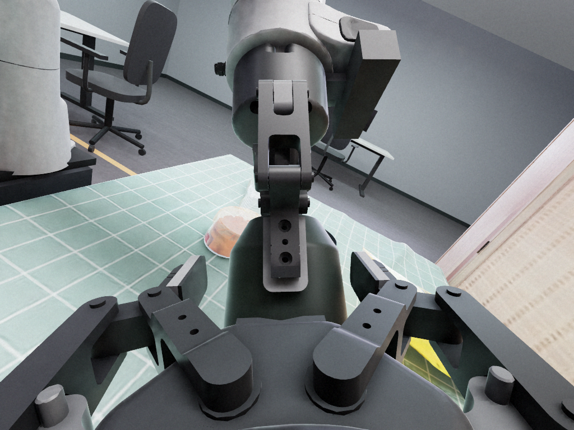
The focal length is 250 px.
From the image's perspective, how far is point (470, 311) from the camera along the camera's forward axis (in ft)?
0.289

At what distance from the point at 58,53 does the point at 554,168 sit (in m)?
0.997

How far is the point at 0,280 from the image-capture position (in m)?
0.234

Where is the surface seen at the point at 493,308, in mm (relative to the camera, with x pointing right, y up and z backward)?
(448, -203, -546)

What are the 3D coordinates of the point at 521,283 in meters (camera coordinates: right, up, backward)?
(0.480, -0.139, -0.515)

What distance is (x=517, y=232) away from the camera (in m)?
0.574

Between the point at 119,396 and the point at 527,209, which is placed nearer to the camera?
the point at 119,396

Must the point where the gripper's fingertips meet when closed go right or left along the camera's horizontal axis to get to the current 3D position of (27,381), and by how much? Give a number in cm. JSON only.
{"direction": "left", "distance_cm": 6.0}

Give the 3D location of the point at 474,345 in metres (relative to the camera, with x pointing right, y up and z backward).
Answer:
(0.058, -0.040, -0.077)

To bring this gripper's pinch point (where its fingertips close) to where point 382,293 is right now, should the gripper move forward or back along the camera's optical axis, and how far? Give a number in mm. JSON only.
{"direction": "back", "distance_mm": 55}

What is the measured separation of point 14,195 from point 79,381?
16.59 inches

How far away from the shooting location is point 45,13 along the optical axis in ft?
0.973

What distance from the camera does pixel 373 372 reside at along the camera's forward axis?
0.064 metres

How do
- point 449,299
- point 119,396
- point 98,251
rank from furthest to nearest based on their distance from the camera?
point 98,251 > point 119,396 > point 449,299

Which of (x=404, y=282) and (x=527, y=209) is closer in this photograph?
(x=404, y=282)

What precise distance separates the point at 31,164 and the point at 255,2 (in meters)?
0.386

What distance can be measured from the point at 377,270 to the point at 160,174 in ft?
1.661

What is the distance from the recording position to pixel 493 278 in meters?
0.578

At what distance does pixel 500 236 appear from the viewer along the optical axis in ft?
1.990

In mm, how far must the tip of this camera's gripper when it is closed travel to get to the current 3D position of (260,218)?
31

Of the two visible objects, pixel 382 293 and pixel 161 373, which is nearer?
pixel 161 373

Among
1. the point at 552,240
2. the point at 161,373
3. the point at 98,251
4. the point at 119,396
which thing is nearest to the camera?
the point at 161,373

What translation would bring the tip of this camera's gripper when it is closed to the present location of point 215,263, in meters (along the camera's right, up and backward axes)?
(-0.099, -0.040, -0.211)

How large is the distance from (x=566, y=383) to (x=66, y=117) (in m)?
0.580

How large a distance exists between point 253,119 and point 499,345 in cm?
17.3

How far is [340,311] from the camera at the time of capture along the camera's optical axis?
13.8 centimetres

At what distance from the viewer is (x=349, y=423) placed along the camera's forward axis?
0.053 m
